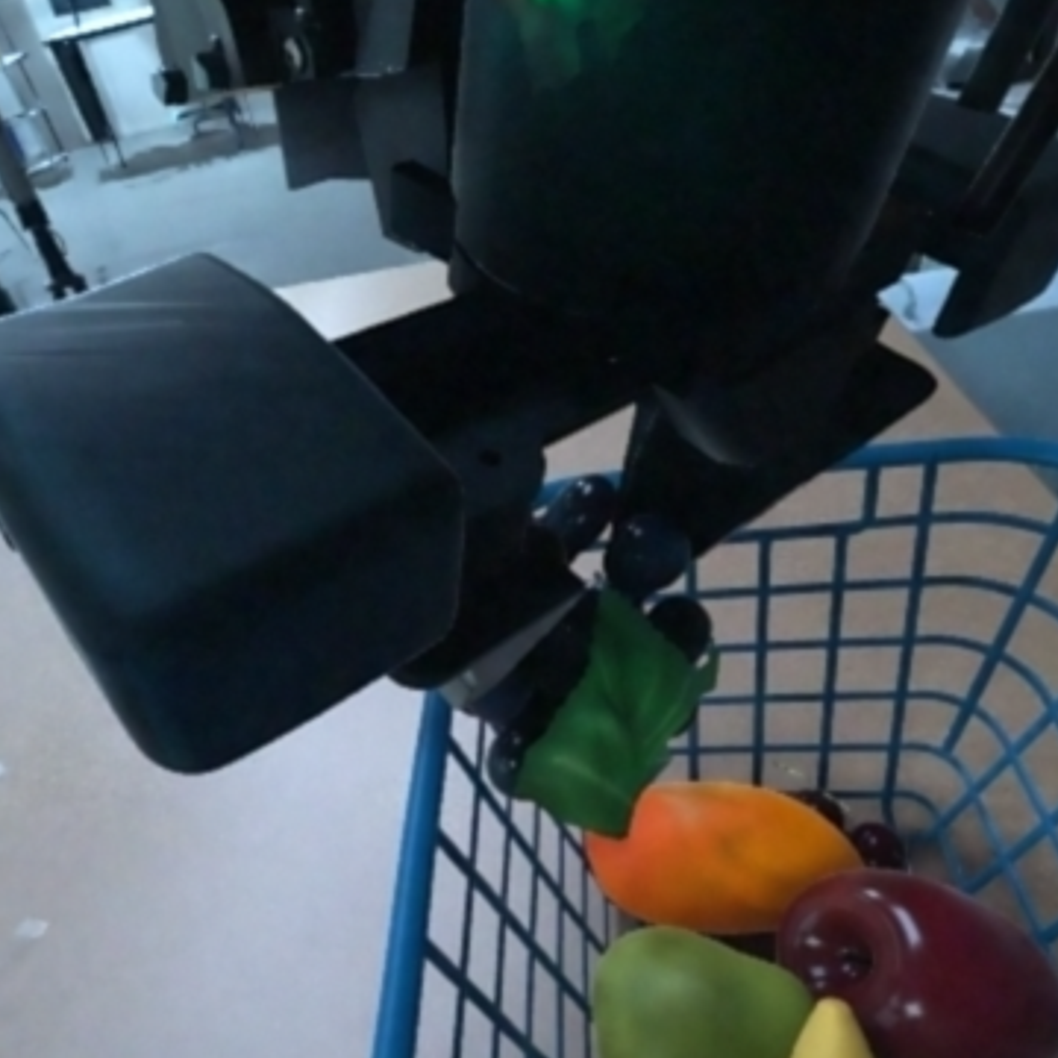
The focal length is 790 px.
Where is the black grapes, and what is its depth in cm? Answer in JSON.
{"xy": [598, 727], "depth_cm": 16.3}
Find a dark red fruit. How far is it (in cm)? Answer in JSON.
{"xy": [991, 1012], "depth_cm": 24.8}
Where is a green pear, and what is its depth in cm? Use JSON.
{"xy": [686, 1050], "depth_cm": 25.5}
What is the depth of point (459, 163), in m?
0.103
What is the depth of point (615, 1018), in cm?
27.0
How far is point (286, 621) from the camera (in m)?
0.072
